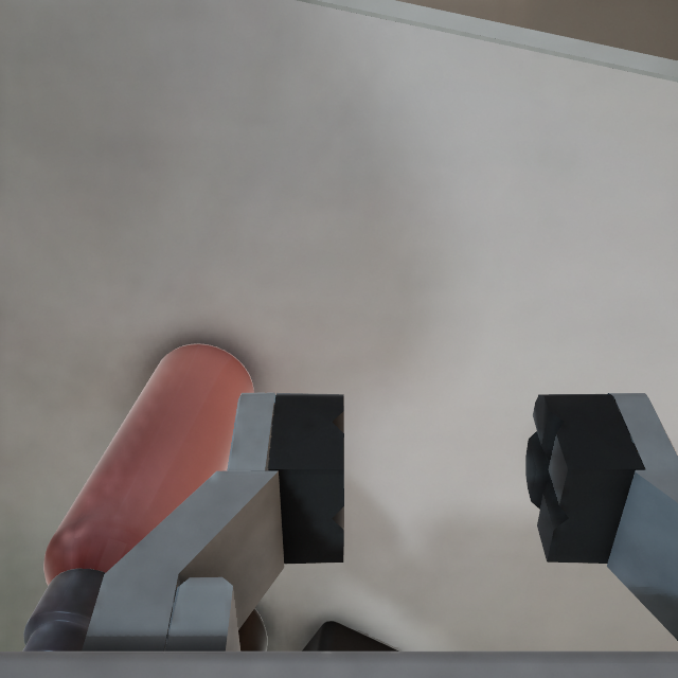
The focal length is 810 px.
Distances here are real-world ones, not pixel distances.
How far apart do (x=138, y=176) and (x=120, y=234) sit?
0.018 meters

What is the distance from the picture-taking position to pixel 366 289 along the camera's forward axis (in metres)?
0.213

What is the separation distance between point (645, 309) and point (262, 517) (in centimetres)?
14.1

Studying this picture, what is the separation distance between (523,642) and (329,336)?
0.129 metres

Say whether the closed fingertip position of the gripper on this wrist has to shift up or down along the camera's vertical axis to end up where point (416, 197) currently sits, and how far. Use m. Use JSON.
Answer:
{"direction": "up", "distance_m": 0.047}

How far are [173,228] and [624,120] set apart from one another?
113 millimetres

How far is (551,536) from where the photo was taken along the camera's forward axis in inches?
4.22

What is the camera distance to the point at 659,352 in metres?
0.211

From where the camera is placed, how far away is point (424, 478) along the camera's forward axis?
0.240 m

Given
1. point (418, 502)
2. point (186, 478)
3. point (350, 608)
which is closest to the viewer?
point (186, 478)

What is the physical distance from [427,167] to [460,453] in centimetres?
8.6

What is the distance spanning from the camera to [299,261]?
0.211m

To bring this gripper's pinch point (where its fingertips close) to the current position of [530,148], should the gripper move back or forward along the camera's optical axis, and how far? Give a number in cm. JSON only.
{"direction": "forward", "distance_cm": 7.0}

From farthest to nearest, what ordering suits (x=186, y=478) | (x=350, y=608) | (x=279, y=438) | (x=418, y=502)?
(x=350, y=608), (x=418, y=502), (x=186, y=478), (x=279, y=438)

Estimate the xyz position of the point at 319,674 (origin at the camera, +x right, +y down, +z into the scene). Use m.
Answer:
(-0.002, 0.028, 0.068)

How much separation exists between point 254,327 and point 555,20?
30.7cm

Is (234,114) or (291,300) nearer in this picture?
(234,114)

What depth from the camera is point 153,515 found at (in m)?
0.166

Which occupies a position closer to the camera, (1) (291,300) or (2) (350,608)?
(1) (291,300)

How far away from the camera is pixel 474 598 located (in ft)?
0.857

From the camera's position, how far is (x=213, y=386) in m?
0.209

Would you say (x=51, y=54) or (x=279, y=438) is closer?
(x=279, y=438)

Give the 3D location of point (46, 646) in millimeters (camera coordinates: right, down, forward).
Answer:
(-51, 54, 142)

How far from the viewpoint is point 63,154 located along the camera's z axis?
0.671 ft

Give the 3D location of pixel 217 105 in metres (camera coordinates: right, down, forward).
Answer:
(-0.029, -0.056, 0.194)

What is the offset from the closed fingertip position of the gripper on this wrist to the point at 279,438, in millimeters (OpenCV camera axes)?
(-22, 0, -16)

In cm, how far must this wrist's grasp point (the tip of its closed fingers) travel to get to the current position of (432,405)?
10.9
